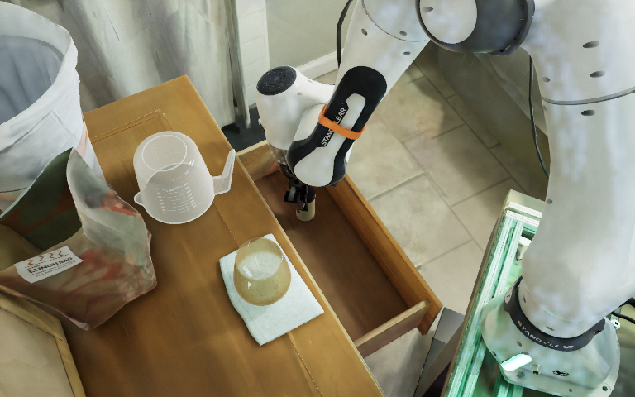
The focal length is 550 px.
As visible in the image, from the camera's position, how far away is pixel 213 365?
0.840 m

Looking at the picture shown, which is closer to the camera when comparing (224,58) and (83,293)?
(83,293)

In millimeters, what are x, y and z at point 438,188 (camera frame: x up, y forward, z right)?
(39, 2052, 452)

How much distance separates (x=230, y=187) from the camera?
100.6 centimetres

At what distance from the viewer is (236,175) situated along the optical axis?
1020 mm

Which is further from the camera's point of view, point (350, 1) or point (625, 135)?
point (350, 1)

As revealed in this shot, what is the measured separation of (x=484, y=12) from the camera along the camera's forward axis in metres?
0.516

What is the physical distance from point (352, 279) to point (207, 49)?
100.2 centimetres

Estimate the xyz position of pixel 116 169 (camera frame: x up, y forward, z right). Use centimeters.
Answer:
(5.5, 102.2, -37.4)

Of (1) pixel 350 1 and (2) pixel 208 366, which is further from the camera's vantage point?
(2) pixel 208 366

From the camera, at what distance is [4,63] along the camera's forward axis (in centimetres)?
82.0

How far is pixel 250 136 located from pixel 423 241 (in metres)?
0.779

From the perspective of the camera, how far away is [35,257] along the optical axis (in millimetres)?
644

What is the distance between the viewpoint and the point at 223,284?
2.980 ft

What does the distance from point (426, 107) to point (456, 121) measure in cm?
13.9

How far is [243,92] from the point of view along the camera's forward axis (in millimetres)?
1946

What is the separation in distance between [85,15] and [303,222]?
76.7cm

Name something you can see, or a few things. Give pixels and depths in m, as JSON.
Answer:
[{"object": "paper bag", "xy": [96, 236], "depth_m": 0.719}, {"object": "clear stemless glass", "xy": [255, 270], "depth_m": 0.900}]
